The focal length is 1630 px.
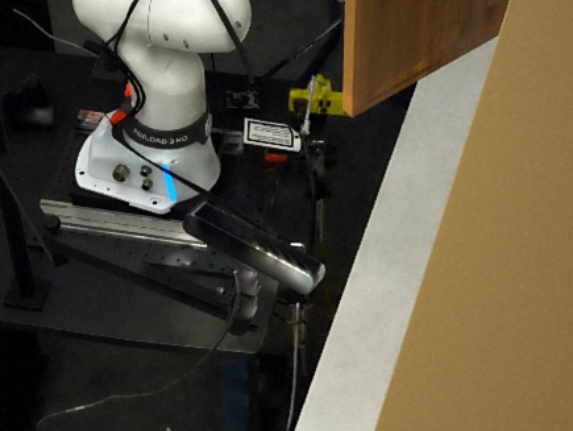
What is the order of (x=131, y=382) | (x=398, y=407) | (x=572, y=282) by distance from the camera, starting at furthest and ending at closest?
(x=131, y=382), (x=572, y=282), (x=398, y=407)

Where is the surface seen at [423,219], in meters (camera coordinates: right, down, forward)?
(0.212, 0.006, 2.527)

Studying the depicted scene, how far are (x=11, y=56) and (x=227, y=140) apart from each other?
45.0 centimetres

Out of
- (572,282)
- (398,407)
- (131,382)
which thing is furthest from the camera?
(131,382)

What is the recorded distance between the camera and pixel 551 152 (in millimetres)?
875

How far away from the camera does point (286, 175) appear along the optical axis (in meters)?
2.614

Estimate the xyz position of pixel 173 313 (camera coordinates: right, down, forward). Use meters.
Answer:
(-0.169, 0.145, 2.428)

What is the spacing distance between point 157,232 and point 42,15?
80.3 centimetres

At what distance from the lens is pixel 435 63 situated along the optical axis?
201.6 centimetres

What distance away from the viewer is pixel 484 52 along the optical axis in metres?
2.780

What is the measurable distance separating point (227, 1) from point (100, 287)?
49.9 centimetres

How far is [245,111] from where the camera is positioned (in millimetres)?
2713

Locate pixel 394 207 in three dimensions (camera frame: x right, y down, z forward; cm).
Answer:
(16.8, -1.2, 254.4)

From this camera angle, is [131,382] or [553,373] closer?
[553,373]

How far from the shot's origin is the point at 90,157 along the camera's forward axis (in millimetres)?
2506

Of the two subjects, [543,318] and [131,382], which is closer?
[543,318]

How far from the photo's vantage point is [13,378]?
3.163 m

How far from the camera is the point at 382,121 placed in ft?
12.778

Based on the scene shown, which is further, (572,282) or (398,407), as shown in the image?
(572,282)

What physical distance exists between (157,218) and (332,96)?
375mm

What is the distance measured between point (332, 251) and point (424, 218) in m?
1.104

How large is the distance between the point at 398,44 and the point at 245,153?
2.380 feet

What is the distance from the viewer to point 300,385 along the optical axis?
11.088ft
